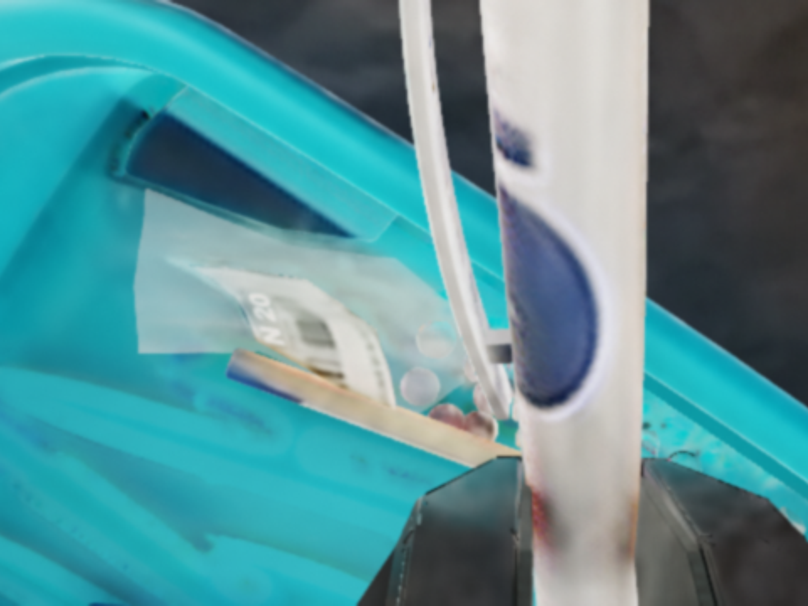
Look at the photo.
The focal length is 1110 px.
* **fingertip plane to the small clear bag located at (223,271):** 64 millimeters
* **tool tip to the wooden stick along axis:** 74 millimeters
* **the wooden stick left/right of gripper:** Left
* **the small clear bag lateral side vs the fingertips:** Left
